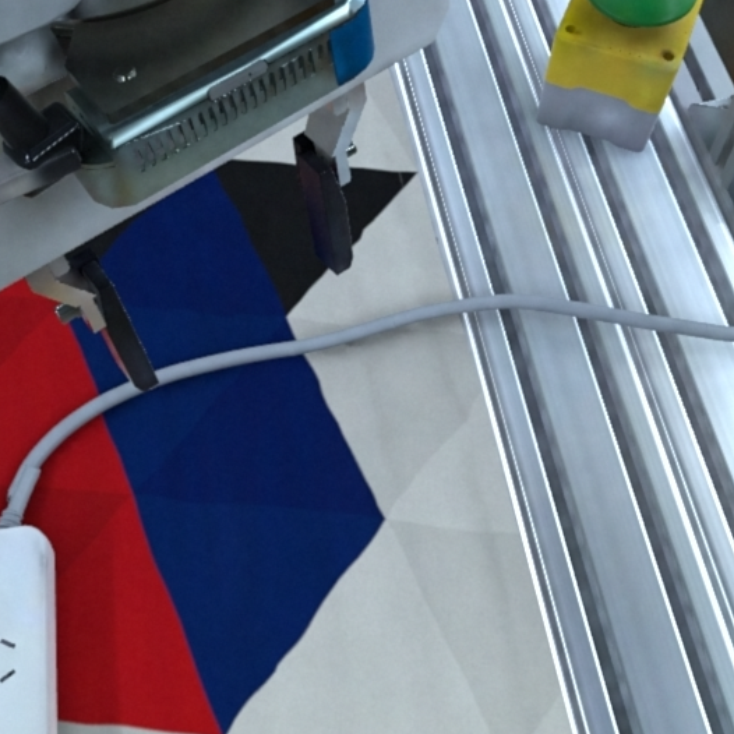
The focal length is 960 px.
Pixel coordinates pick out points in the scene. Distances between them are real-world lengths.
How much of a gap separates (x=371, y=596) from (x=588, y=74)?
31.2cm

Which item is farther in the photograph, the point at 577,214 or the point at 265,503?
the point at 577,214

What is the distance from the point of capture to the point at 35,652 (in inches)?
15.88

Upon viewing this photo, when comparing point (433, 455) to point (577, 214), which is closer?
point (433, 455)

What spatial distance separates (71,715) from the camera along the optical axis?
41.8cm

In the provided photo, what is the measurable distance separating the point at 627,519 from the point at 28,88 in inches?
13.37

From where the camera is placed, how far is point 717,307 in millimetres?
527

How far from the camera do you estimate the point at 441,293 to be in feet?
1.729

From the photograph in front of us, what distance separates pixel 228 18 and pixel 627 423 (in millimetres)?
329

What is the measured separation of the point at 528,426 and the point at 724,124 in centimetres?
21.6

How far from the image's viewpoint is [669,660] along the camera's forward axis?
43.5cm

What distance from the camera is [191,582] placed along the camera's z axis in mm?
448

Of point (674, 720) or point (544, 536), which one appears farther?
point (544, 536)

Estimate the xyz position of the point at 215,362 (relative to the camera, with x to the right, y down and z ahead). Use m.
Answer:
(-0.079, -0.003, 0.498)

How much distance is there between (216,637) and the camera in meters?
0.436

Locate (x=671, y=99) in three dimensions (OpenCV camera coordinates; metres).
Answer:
(0.189, -0.166, 0.604)

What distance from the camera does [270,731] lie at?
414mm
